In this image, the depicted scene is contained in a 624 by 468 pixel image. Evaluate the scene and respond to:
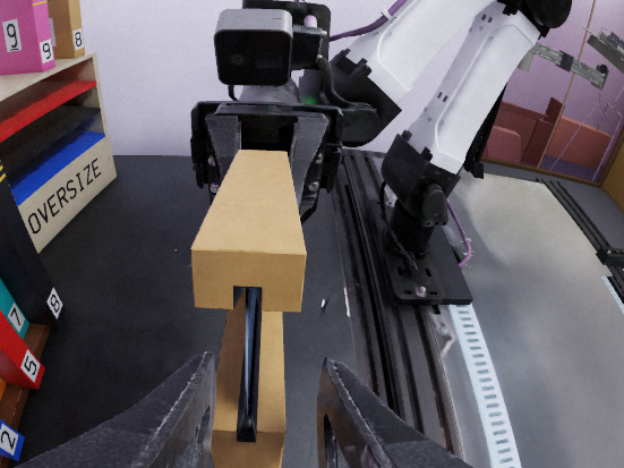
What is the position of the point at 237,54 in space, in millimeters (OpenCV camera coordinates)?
(-39, -98, 178)

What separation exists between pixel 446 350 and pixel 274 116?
329 millimetres

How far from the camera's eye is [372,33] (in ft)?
0.978

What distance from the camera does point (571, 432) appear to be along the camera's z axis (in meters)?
0.312

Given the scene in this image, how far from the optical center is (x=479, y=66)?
1.044 ft

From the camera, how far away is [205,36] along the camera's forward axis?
1.870ft

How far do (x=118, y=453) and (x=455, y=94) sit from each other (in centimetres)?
39.6

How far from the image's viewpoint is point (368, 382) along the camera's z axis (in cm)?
37.4

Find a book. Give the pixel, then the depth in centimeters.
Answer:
(19, 45), 32.2 centimeters

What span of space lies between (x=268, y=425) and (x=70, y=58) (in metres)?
0.547

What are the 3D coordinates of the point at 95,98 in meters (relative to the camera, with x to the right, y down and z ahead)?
(-0.332, -0.218, 0.467)

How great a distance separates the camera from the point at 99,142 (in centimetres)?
49.9

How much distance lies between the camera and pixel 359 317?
44.2cm

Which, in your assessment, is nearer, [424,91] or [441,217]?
[441,217]

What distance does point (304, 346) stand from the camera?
378mm

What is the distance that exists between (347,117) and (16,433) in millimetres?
408

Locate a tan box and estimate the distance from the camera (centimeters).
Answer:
[69, 37], 37.7 centimeters

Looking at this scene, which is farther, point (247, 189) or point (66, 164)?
point (66, 164)

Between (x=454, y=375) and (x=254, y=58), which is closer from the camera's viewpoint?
(x=254, y=58)
